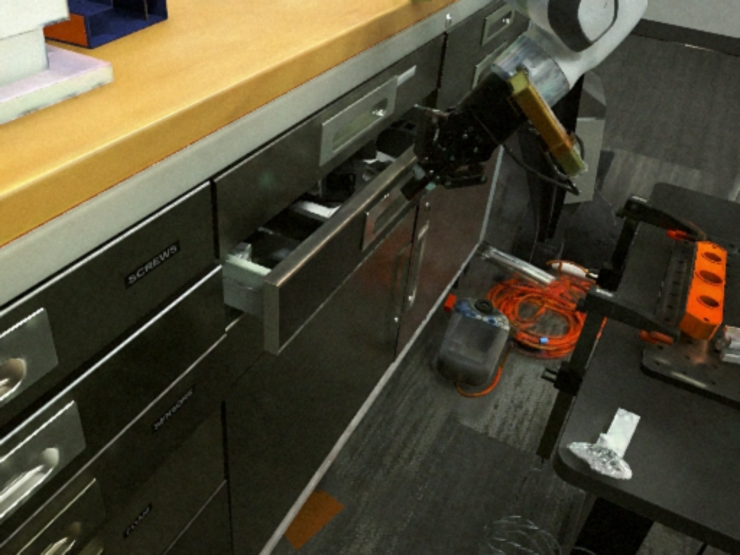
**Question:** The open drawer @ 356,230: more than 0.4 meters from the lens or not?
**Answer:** Yes.

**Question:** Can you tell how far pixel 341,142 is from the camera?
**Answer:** 0.808 meters.

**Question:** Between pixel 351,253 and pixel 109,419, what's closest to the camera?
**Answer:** Pixel 109,419.

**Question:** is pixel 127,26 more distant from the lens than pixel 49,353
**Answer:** Yes.

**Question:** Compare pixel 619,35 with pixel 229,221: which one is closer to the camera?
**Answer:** Pixel 229,221.

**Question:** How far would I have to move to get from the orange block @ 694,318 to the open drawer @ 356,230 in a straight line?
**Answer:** 0.363 meters.

